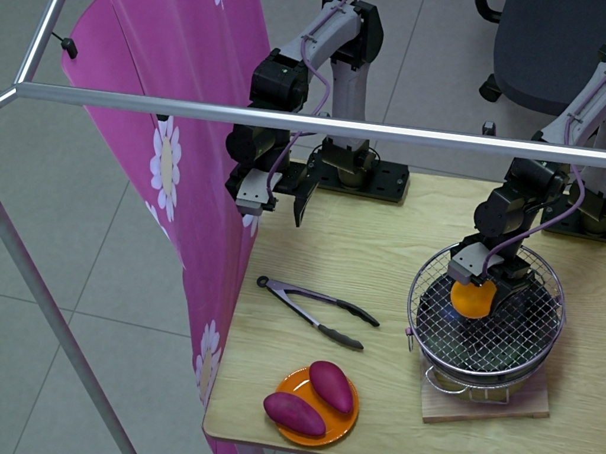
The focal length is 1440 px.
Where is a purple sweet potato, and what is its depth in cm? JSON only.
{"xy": [292, 415], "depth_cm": 248.1}
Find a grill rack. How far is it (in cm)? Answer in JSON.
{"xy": [518, 367], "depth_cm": 234.5}
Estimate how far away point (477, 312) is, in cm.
231.8
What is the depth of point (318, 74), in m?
2.22
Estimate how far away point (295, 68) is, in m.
2.26
